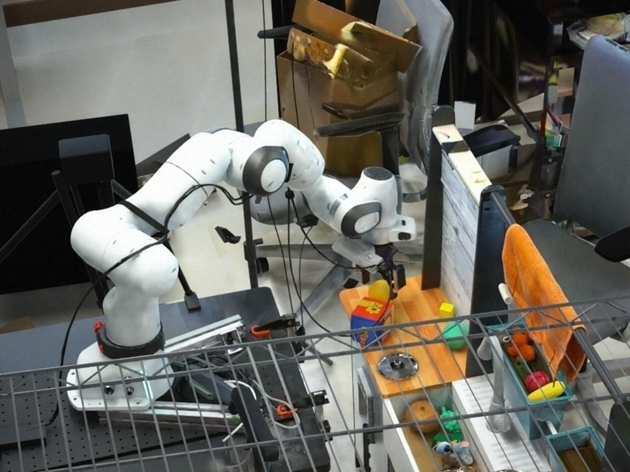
1. Estimate how far from the lens the orange towel @ (522, 288) is. Use m.
2.75 m.
2. Estimate how far from the lens the point at (111, 275) is. Use m.
2.68 m.
3. Estimate how far from the lens the point at (279, 149) is. Use m.
2.83 m.
4. Estimate how far from the lens the point at (456, 449) is. Use m.
3.07 m.
5. Estimate how far from the lens the point at (322, 81) is. Use m.
3.82 m.
